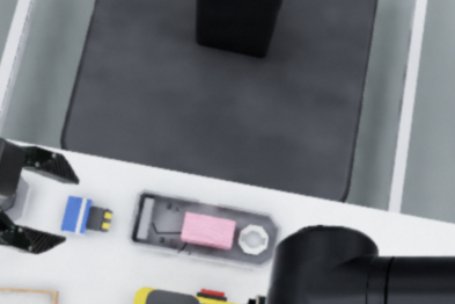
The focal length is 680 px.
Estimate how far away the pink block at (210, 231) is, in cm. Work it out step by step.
Actual size ≈ 6.3 cm
Edge pixels: (183, 226), (232, 235)
Size in pixels = √((232 - 183)² + (235 - 226)²) = 50 px
Distance from the camera = focal length × actual size / size in pixels = 680 × 6.3 / 50 = 85.7 cm
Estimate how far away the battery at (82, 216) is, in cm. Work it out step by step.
Actual size ≈ 5.7 cm
Edge pixels: (65, 212), (111, 223)
Size in pixels = √((111 - 65)² + (223 - 212)²) = 47 px
Distance from the camera = focal length × actual size / size in pixels = 680 × 5.7 / 47 = 82.5 cm
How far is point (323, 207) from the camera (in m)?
0.913
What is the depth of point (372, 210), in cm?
92.1
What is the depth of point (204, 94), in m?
1.348
